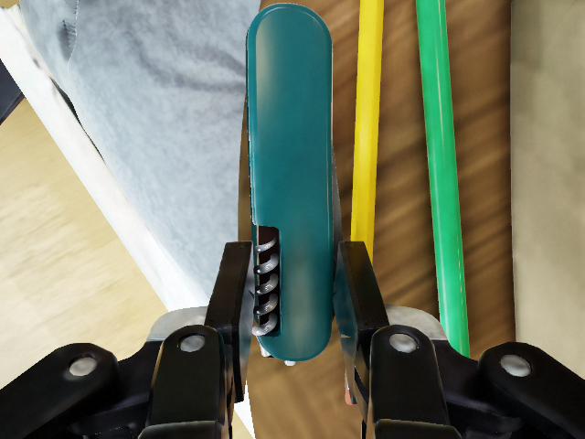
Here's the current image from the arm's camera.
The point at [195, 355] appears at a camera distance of 3.4 inches.
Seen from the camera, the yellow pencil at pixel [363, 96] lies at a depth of 5.8 inches.
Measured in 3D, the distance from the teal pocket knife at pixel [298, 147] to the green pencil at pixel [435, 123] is 2.1 inches.
